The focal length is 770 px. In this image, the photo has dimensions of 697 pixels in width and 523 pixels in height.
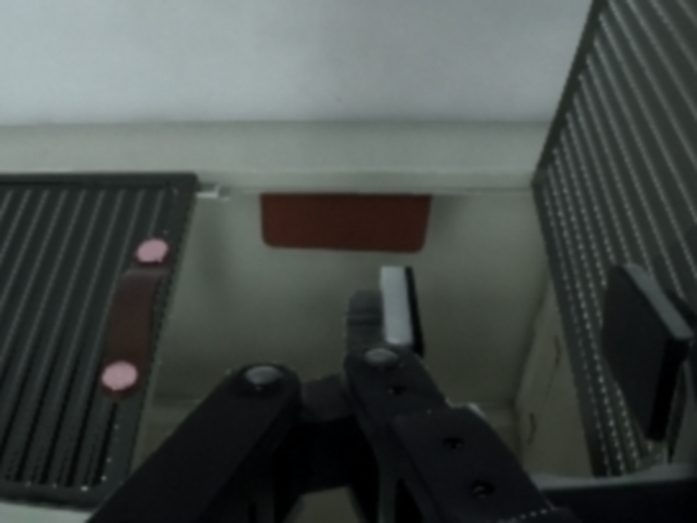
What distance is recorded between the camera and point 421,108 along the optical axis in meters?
0.44

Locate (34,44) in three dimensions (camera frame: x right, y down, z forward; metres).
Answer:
(-0.182, -0.123, 0.408)

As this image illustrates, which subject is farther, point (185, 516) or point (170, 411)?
point (170, 411)

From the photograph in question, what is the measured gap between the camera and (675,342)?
0.13 meters

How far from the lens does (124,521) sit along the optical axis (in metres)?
0.08

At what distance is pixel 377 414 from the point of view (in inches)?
4.17

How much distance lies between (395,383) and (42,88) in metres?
0.39

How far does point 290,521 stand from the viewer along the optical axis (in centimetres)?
11.7

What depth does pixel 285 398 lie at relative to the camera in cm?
10.9

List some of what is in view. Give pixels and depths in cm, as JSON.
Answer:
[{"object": "reddish-brown block", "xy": [375, 226], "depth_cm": 45.0}]

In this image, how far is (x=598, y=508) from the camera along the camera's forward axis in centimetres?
8.8

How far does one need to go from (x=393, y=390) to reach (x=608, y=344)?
0.07 meters

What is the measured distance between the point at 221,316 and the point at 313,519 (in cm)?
17.2

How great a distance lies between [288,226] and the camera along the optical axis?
0.45 metres

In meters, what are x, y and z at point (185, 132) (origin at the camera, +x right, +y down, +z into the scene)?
(-0.095, -0.075, 0.441)
